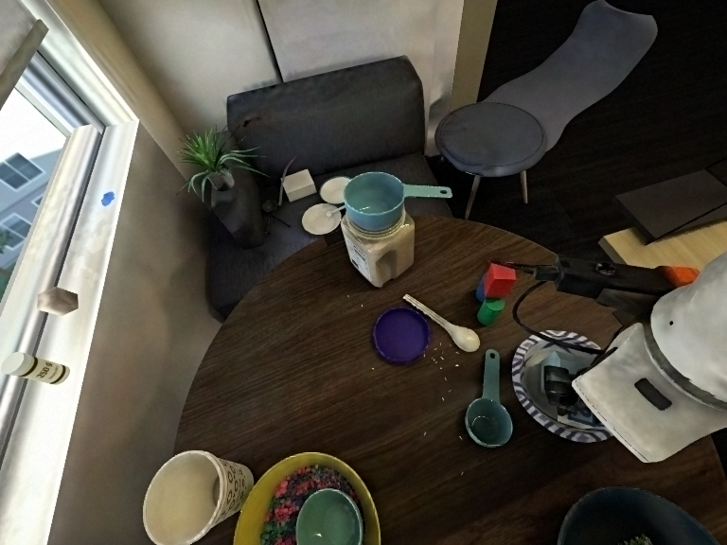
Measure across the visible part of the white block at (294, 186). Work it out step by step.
Real span ≈ 14.1 cm
Edge pixels: (284, 190), (312, 180)
Span in pixels = √((312 - 284)² + (190 - 180)²) = 30 px
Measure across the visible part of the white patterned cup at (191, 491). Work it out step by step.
Real span ≈ 9.0 cm
Edge pixels: (169, 460), (215, 524)
Span in pixels = √((215 - 169)² + (524 - 460)²) = 79 px
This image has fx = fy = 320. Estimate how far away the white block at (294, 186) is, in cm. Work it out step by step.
Depth = focal length × real span / span in pixels = 320 × 14.1 / 30 = 150.4 cm
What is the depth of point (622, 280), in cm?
29.9
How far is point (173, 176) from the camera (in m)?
1.488
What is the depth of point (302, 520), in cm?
39.3
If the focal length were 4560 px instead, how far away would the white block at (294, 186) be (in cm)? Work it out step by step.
Depth = focal length × real span / span in pixels = 4560 × 14.1 / 30 = 2143.2 cm
